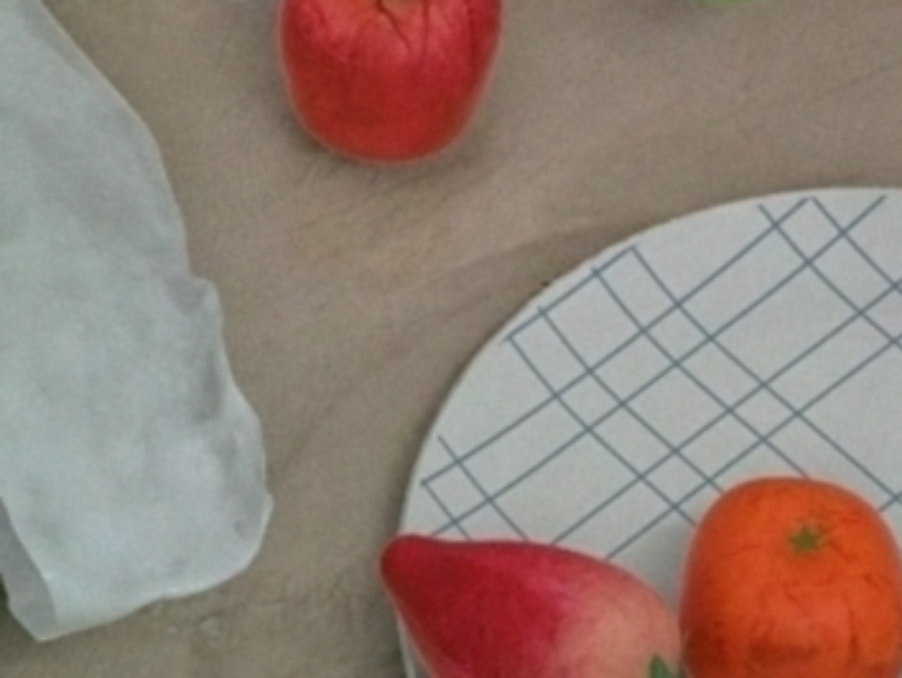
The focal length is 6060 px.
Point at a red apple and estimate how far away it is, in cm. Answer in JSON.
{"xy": [411, 59], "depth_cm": 156.4}
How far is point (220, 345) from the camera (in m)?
1.458
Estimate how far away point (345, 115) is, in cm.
157.6
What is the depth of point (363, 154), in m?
1.589
